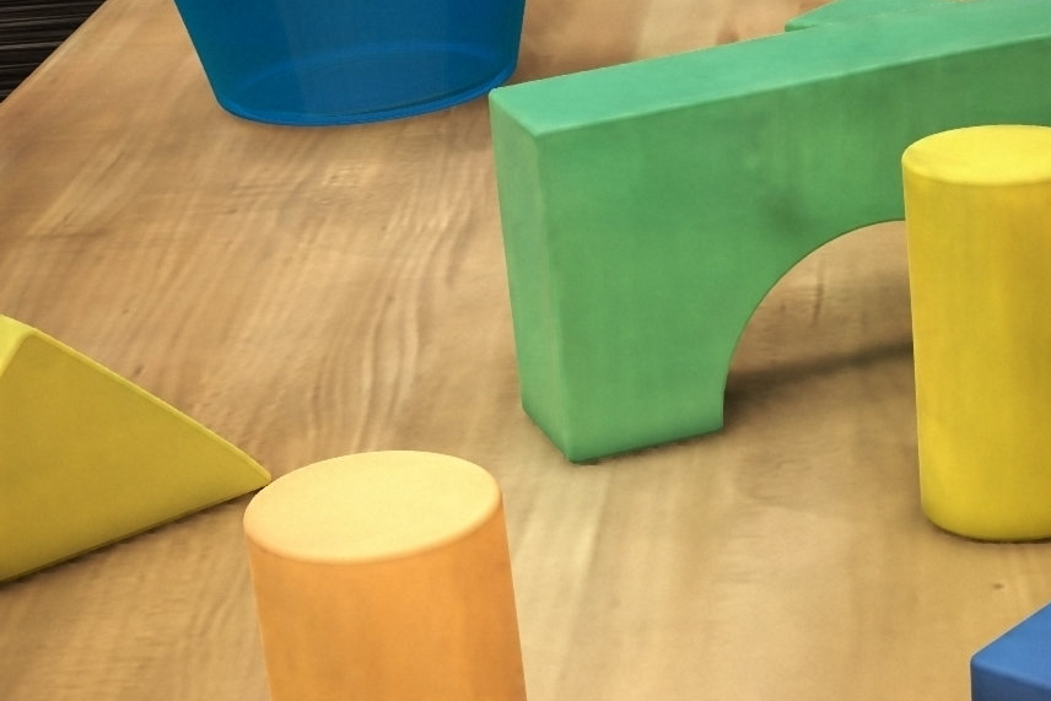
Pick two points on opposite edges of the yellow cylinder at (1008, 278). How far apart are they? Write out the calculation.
Actual span ≈ 8.2 cm
Opposite edges: (1000, 125), (1024, 540)
Span in pixels = √((1024 - 1000)² + (540 - 125)²) = 416 px
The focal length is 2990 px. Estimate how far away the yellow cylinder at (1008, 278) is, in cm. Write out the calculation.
Depth = focal length · actual span / span in pixels = 2990 · 8.2 / 416 = 58.9 cm
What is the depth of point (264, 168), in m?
0.89
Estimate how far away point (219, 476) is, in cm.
64.3
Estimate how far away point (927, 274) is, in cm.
57.8
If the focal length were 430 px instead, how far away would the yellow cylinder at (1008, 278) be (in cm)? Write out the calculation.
Depth = focal length · actual span / span in pixels = 430 · 8.2 / 416 = 8.5 cm
